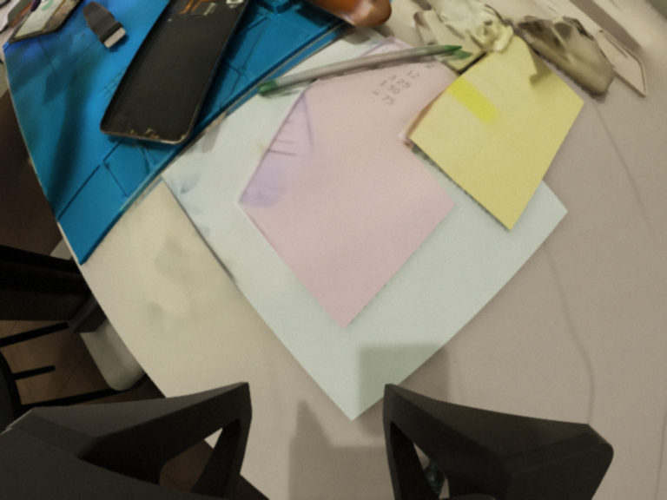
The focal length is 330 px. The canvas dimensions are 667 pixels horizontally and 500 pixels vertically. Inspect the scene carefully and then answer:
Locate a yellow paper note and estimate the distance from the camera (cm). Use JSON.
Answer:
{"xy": [480, 115], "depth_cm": 17.8}

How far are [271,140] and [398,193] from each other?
79mm

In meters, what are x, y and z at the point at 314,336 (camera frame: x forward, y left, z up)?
(0.164, 0.010, -0.044)

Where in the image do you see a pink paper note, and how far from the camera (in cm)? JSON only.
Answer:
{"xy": [333, 233], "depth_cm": 17.1}

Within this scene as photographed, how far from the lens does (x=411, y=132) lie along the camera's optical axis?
0.563 feet

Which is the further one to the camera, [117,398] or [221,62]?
[117,398]

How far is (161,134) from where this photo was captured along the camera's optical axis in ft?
0.597

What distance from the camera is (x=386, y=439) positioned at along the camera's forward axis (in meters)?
0.092

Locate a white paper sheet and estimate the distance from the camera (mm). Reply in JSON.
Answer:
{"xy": [390, 350], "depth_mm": 162}

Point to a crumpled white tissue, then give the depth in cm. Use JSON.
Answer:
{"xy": [451, 14], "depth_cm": 18.4}

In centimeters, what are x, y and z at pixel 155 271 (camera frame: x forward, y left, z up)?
(17.5, 10.6, -1.3)

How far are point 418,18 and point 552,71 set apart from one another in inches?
4.45

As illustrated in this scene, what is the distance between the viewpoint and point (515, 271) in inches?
6.53

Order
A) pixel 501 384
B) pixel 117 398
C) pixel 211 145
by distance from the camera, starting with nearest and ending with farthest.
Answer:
pixel 501 384, pixel 211 145, pixel 117 398

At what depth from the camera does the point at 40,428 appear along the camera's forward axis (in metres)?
0.029

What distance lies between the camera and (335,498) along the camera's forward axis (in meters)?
0.150

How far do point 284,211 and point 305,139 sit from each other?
4.5 cm

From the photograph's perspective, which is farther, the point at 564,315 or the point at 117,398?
the point at 117,398

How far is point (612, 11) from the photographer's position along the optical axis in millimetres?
209

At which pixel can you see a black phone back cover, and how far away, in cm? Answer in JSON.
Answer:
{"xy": [165, 77], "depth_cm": 18.9}

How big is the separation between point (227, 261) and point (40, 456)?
0.151 metres

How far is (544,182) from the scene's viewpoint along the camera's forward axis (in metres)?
0.176
